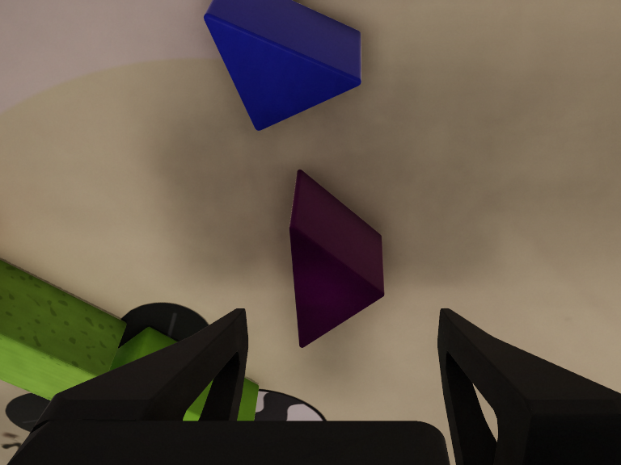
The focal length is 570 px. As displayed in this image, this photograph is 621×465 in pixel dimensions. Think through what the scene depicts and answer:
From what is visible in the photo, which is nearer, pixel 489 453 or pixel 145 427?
pixel 145 427

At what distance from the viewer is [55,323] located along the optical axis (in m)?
0.214

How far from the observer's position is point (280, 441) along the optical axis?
93 millimetres

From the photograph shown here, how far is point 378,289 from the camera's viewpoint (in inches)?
6.81

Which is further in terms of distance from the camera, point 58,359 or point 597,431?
point 58,359

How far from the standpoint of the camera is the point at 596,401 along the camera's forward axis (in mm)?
96

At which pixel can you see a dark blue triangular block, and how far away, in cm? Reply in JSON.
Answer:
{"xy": [310, 53], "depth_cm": 12.6}

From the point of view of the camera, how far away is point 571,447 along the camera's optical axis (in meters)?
0.097

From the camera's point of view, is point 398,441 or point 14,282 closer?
point 398,441

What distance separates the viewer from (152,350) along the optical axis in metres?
0.231

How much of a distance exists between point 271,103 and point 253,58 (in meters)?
0.011

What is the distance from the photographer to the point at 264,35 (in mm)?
123

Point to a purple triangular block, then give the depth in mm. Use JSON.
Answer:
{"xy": [339, 273], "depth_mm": 168}

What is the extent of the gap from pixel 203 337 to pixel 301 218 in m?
0.043

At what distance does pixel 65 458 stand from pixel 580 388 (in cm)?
9.0

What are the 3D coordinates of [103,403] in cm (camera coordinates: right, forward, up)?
(-3.6, 10.2, -3.0)

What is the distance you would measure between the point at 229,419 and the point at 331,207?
0.069 m

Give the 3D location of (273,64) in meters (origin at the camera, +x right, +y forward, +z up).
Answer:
(-0.008, 0.126, 0.037)

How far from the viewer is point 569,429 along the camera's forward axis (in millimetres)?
95
